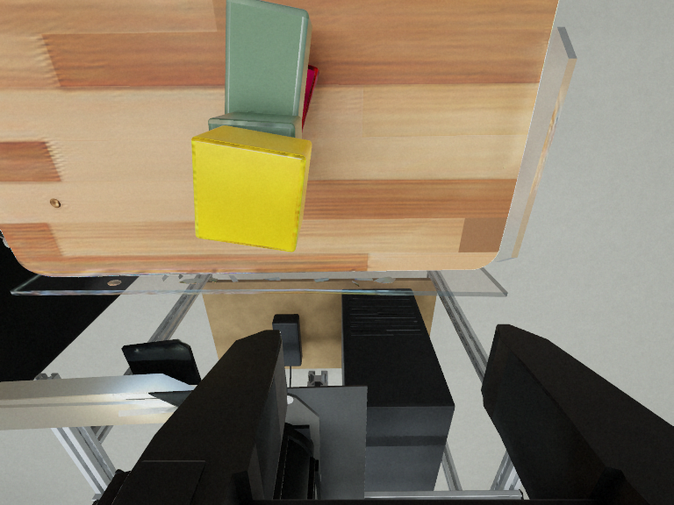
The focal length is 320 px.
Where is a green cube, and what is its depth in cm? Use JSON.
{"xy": [291, 127], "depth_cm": 10.4}
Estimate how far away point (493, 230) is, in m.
0.250
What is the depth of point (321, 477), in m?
0.331
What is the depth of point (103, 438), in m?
0.390
